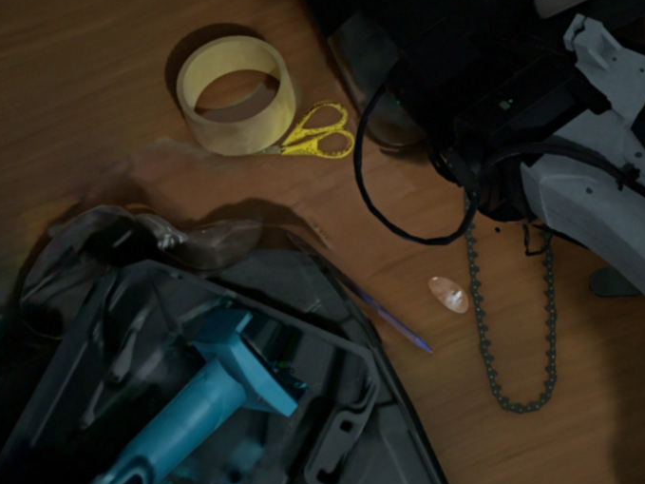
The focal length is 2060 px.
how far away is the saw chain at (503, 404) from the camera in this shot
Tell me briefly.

About 1.50 m from the camera.

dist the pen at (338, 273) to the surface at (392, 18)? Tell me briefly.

About 0.20 m.

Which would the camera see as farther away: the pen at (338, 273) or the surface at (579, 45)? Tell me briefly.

The pen at (338, 273) is more distant.

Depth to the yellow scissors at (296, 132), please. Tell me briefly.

Depth: 1.63 m.

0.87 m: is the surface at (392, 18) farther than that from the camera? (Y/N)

Y

